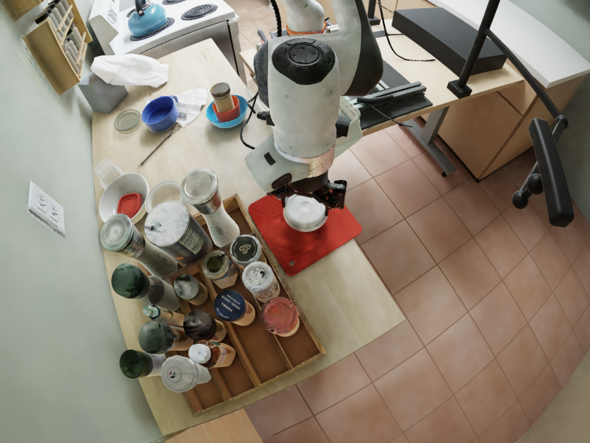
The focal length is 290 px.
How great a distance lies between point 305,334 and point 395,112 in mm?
683

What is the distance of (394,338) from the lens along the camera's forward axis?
51.94 inches

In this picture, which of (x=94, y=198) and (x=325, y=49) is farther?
(x=94, y=198)

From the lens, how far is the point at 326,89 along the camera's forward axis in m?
0.283

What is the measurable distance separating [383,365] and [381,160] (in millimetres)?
1217

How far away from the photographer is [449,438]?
1.052m

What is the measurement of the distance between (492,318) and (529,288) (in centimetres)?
36.7

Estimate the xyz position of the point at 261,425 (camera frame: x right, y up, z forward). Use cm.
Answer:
(-16.0, -96.9, 115.7)

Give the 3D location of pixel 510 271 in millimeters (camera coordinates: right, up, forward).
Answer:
(1295, -303, 1418)

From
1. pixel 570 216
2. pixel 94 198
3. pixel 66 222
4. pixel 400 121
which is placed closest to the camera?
pixel 570 216

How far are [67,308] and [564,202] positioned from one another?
75.0 cm

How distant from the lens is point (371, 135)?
74.27 inches

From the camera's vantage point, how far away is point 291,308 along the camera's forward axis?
42.0cm

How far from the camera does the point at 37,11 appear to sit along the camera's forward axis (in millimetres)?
504

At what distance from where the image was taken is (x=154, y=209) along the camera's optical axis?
1.561ft

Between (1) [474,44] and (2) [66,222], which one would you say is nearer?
(2) [66,222]

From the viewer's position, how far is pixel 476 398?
1.130 metres
